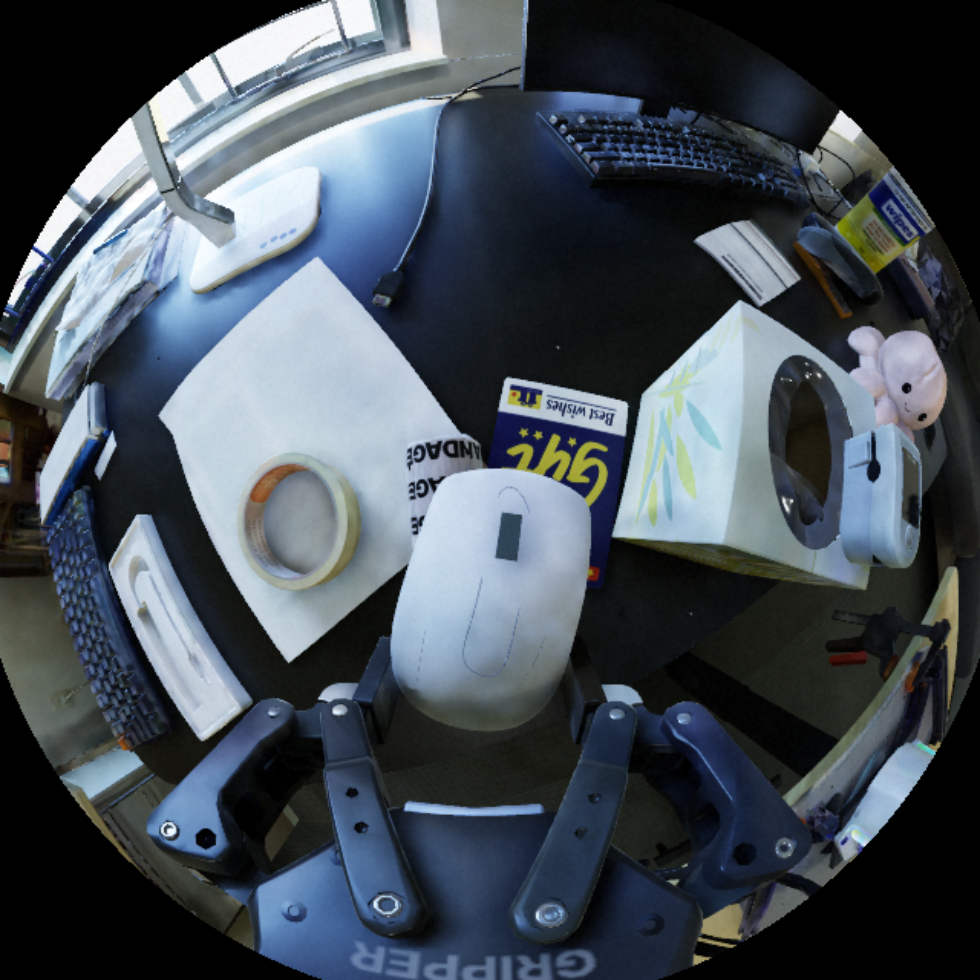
Depth of the white computer mouse at (x=496, y=585) from the viewer? Use a full sentence.
Answer: The depth of the white computer mouse at (x=496, y=585) is 100 millimeters.
How wide is the white computer mouse at (x=496, y=585), so I know how far to open the claw? Use a full sentence.
Answer: The breadth of the white computer mouse at (x=496, y=585) is about 56 millimeters.
Give me the range from the camera to the white flat box at (x=212, y=702). Use a full sentence.
Answer: The estimated depth of the white flat box at (x=212, y=702) from the camera is 204 millimeters.
Could you estimate how far the striped white card at (x=743, y=251) is from the camera? Use a full sentence.
Answer: Seen from the camera, the striped white card at (x=743, y=251) lies at a depth of 261 millimeters.
I'd like the distance from the camera to the blue-grey keyboard at (x=121, y=642). Use a full sentence.
Answer: The distance between the lens and the blue-grey keyboard at (x=121, y=642) is 209 millimeters.
